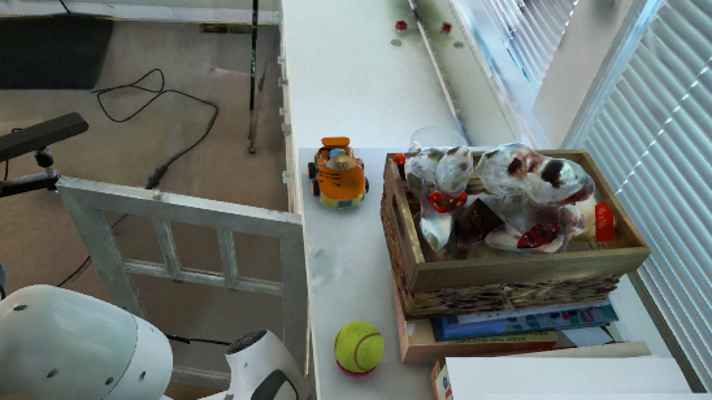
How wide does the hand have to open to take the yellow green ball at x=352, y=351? 6.2 cm wide.
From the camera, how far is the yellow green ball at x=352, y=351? Roughly 62.2 cm.
